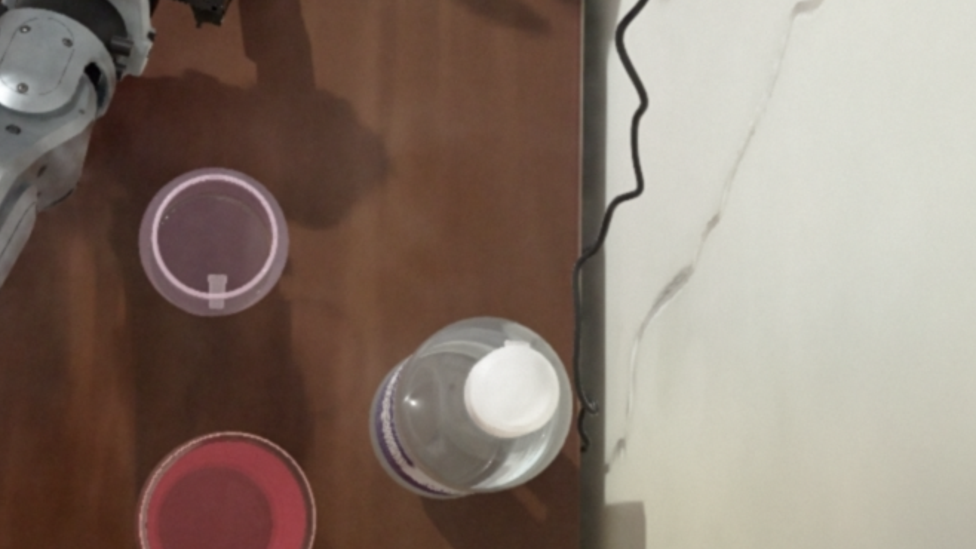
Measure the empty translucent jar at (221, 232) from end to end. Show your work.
True size ≈ 6.4 cm
Edges: (161, 293), (266, 188)
Apparent size = √((266 − 161)² + (293 − 188)²) = 148 px
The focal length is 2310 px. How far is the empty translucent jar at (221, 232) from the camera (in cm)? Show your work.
Distance from the camera = focal length × true size / apparent size = 2310 × 6.4 / 148 = 99.9 cm
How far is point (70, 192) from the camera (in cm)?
92.6
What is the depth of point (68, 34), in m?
0.917
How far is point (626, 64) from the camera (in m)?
0.830
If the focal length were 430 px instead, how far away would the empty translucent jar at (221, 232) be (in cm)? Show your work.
Distance from the camera = focal length × true size / apparent size = 430 × 6.4 / 148 = 18.6 cm
